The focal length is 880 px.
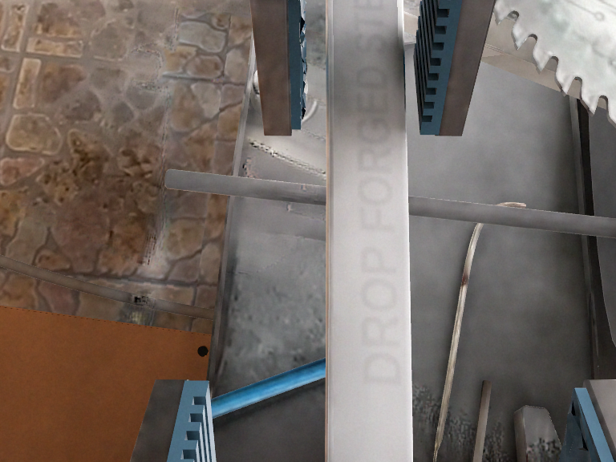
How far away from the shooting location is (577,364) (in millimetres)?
549

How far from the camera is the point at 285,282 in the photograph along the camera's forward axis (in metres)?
0.543

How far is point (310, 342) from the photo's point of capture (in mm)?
532

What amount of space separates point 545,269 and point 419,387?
0.117 meters

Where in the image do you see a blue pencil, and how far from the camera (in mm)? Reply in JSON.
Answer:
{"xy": [314, 370], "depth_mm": 510}

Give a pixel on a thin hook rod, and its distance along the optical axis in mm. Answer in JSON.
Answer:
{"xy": [451, 373], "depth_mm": 530}

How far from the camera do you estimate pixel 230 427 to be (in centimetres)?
51.0

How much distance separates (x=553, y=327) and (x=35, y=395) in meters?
0.645

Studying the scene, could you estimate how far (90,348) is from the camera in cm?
101.3

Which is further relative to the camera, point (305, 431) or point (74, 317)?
point (74, 317)

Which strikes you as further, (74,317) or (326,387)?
(74,317)

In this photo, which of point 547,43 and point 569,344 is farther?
point 569,344

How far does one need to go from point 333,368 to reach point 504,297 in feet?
1.315

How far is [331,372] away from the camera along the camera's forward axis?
17.6 cm

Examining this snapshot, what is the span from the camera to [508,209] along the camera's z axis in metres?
0.513

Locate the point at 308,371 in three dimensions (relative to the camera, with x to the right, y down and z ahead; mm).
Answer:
(0, 81, 509)

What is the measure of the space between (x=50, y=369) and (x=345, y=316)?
2.911 feet

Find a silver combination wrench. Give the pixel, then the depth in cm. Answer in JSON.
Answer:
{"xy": [366, 270], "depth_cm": 18.0}

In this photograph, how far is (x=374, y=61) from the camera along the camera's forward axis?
0.190m

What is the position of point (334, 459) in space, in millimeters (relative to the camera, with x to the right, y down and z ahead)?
(5, 45, 172)
